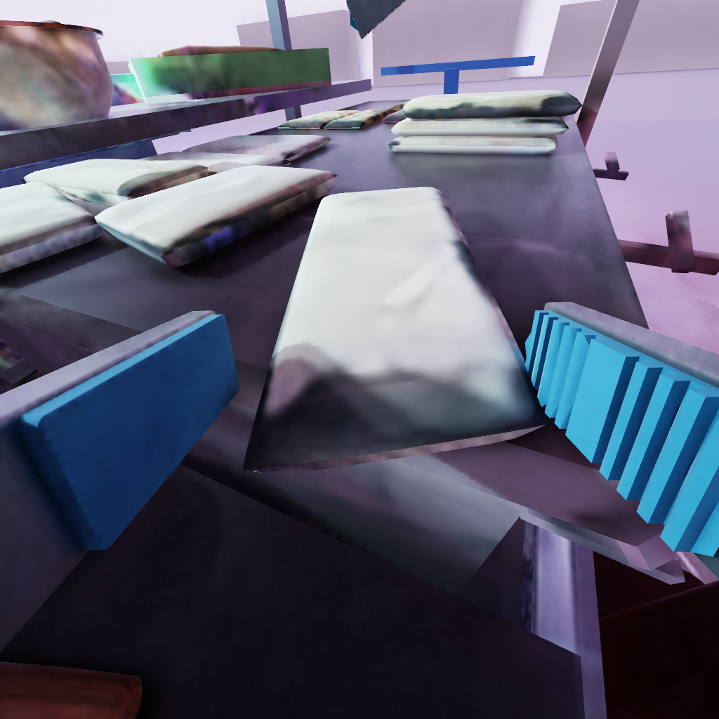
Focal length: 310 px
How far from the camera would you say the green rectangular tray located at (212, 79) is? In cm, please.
Roughly 59.8 cm.
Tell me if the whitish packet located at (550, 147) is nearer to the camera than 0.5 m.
Yes.
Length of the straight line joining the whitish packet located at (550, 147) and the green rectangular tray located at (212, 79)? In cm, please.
Roughly 64.9 cm.
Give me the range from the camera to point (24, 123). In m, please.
Roughly 0.328 m.
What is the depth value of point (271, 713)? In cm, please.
Roughly 14.7 cm.
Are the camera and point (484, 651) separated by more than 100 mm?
Yes.
